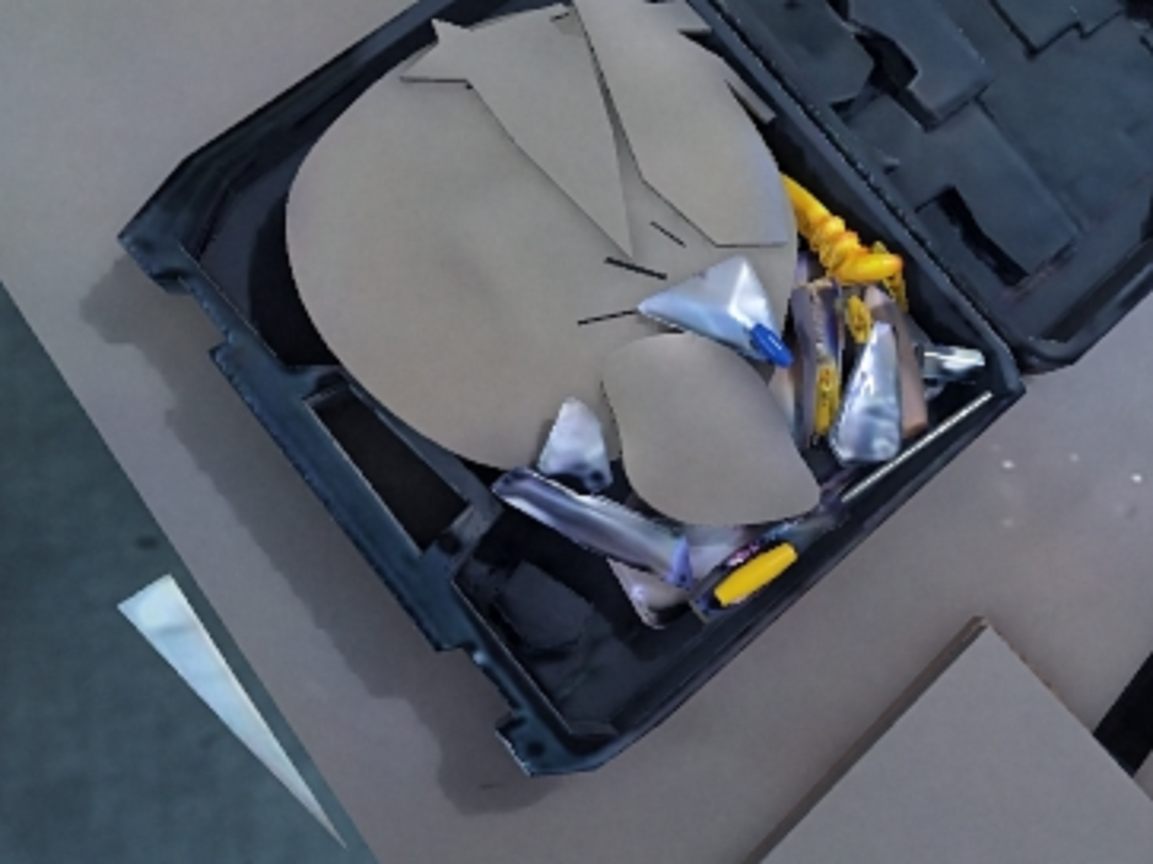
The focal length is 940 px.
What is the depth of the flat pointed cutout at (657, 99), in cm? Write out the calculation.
Physical span ≈ 6.6 cm
Edge pixels: (616, 116), (733, 70)
Span in the image = √((733 - 616)² + (116 - 70)²) = 126 px
Depth = focal length × physical span / span in the image = 940 × 6.6 / 126 = 49.2 cm
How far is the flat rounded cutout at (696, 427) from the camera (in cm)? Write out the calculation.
Physical span ≈ 9.7 cm
Edge pixels: (652, 336), (742, 523)
Span in the image = √((742 - 652)² + (523 - 336)²) = 208 px
Depth = focal length × physical span / span in the image = 940 × 9.7 / 208 = 43.8 cm
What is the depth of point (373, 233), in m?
0.447
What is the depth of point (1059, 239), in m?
0.515
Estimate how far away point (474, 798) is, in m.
0.449
